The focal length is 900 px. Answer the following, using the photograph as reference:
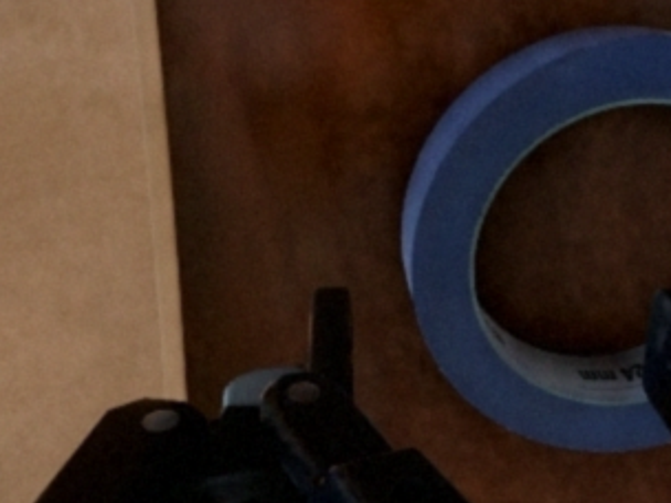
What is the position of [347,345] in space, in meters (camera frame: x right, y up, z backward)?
(0.002, -0.015, -0.141)

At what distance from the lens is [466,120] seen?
0.689ft

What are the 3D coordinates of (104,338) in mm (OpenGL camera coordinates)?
(-62, -24, -246)

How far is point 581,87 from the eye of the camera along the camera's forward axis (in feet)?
0.670

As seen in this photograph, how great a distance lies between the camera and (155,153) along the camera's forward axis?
9.05 inches

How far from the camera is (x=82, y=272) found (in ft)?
0.787

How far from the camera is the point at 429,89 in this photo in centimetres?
23.2

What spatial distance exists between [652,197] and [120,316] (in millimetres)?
148

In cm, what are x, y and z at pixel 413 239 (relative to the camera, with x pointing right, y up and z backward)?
(1.9, 0.3, -21.6)

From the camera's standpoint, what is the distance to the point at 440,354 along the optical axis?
22.7 cm

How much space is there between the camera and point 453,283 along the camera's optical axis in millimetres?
220

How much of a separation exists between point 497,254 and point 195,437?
150 millimetres

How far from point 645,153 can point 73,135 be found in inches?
5.88

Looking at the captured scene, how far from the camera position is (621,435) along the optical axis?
23.6 centimetres

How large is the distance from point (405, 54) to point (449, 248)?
0.052 metres

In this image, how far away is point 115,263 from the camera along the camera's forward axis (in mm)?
239

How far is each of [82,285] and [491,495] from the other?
0.136 metres

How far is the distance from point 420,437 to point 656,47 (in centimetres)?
13.0
